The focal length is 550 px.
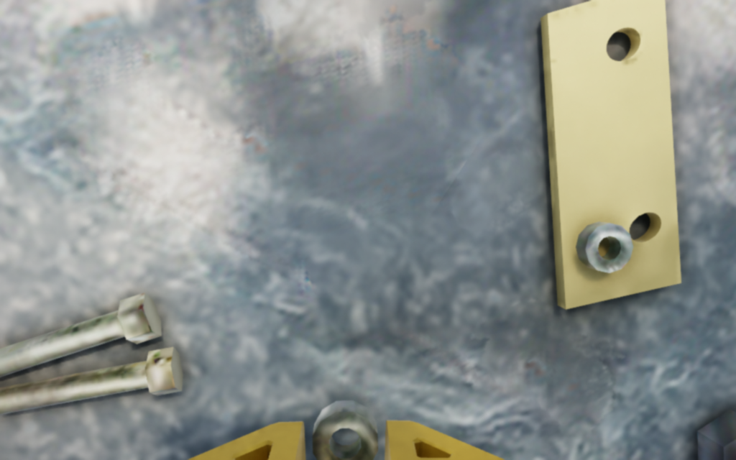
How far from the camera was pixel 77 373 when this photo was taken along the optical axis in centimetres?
11.5

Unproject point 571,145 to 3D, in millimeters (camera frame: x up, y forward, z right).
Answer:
(18, 120, 44)

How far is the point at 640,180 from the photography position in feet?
0.402

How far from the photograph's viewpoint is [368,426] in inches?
3.49

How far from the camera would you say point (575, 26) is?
0.387ft

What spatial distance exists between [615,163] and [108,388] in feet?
0.385

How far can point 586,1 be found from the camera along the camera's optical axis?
0.118 m

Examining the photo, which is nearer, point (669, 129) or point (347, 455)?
point (347, 455)

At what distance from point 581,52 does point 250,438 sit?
0.100 meters

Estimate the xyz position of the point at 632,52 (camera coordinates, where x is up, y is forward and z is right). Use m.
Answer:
(0.039, 0.122, 0.058)

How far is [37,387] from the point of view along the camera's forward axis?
0.370ft

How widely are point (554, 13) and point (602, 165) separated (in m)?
0.034

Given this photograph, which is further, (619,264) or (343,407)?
(619,264)

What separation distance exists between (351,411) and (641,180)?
8.2 centimetres

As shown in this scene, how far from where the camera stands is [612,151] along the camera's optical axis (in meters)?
0.121

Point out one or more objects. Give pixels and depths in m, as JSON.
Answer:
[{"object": "yellow metal plate", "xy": [622, 126], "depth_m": 0.121}, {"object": "silver nut", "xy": [338, 412], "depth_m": 0.088}]

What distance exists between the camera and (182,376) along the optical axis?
0.392 feet

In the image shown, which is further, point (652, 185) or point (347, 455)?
point (652, 185)
